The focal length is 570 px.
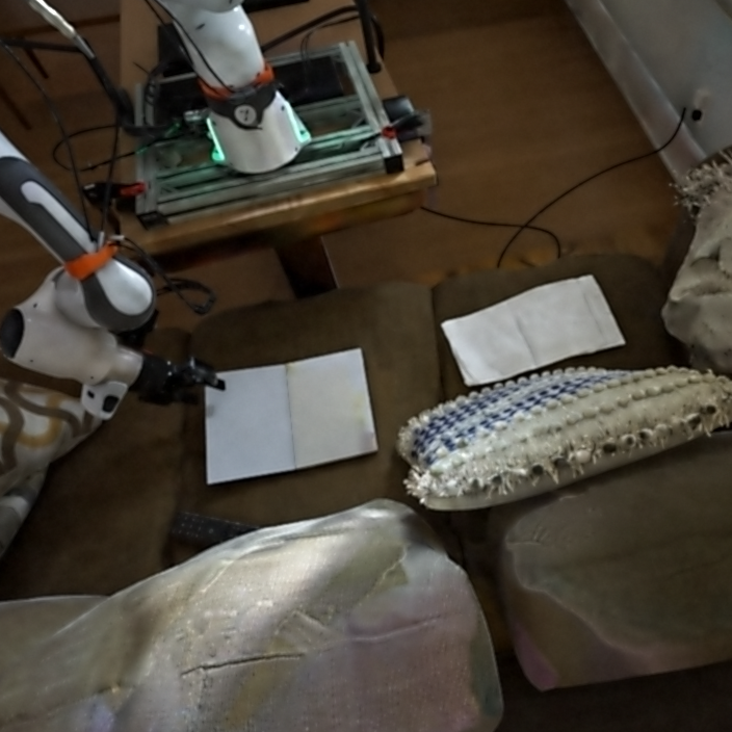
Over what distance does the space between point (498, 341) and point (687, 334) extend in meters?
0.372

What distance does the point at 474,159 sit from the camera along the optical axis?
2240 mm

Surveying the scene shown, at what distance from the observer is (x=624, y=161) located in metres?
2.062

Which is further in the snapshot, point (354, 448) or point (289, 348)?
point (289, 348)

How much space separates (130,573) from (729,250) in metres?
1.209

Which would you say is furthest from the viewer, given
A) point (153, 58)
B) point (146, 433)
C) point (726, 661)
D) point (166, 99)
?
point (153, 58)

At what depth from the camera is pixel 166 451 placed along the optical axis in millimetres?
1186

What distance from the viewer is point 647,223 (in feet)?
6.196

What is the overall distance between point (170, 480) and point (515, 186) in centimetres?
162.1

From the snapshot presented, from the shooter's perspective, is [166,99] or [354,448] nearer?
[354,448]

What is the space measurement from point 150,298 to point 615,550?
736 millimetres

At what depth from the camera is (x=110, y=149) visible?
2678mm

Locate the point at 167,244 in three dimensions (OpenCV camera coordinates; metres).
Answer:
(-0.354, -0.228, 1.150)

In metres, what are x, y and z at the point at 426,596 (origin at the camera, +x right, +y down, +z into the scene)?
(0.067, 0.233, 0.571)

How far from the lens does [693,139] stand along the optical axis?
1841mm

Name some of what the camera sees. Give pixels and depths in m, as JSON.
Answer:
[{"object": "booklet", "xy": [310, 406], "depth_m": 1.154}, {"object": "white towel", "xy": [537, 313], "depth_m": 1.151}, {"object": "cushion", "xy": [643, 566], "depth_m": 0.520}]

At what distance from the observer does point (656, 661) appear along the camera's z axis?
0.482 metres

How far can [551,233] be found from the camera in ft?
6.328
